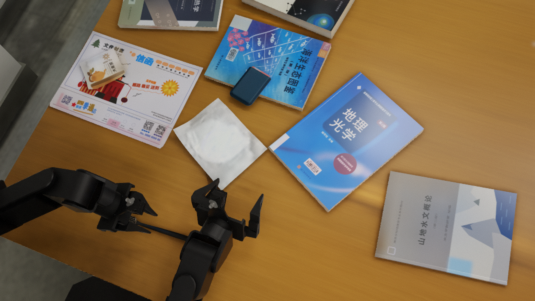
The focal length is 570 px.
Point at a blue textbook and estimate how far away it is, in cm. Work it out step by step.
Pixel: (340, 127)
Edge pixels: (297, 179), (391, 100)
Size in pixels = √((391 − 297)² + (179 − 100)²) = 123 px
True size ≈ 28.6 cm
Depth = focal length × true size ÷ size in pixels = 570 × 28.6 ÷ 123 = 132.5 cm
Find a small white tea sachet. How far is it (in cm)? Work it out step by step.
Pixel: (113, 60)
Edge pixels: (85, 77), (125, 59)
Size in pixels = √((125 − 85)² + (77 − 59)²) = 44 px
True size ≈ 10.9 cm
Depth = focal length × true size ÷ size in pixels = 570 × 10.9 ÷ 44 = 141.2 cm
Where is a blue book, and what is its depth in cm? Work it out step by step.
Pixel: (280, 48)
Edge pixels: (220, 43), (317, 78)
Size in pixels = √((317 − 220)² + (78 − 43)²) = 103 px
True size ≈ 26.0 cm
Depth = focal length × true size ÷ size in pixels = 570 × 26.0 ÷ 103 = 143.9 cm
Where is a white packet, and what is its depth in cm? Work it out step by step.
Pixel: (228, 148)
Edge pixels: (196, 161), (240, 121)
Size in pixels = √((240 − 196)² + (161 − 121)²) = 59 px
True size ≈ 14.1 cm
Depth = focal length × true size ÷ size in pixels = 570 × 14.1 ÷ 59 = 136.2 cm
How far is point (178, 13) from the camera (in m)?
1.458
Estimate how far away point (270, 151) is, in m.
1.311
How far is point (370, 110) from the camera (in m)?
1.306
